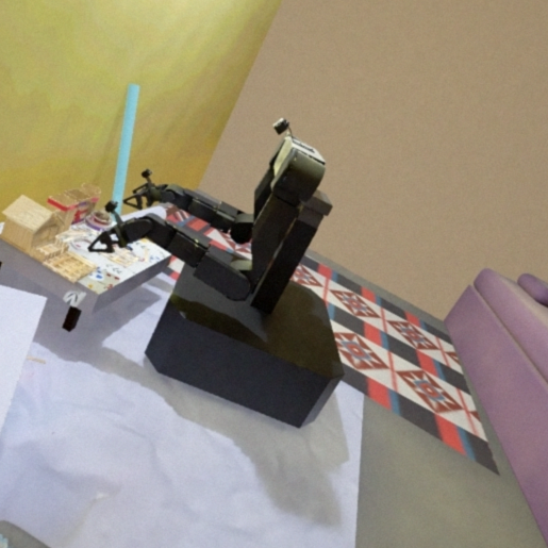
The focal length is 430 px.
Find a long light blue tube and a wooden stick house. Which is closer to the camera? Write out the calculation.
Long light blue tube: pixel (129, 127), depth ≈ 166.0 cm
Wooden stick house: pixel (36, 228), depth ≈ 123.2 cm
Comparison: 123.2 < 166.0
Closer: wooden stick house
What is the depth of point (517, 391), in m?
1.971
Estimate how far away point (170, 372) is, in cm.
130.2
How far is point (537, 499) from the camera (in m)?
1.567
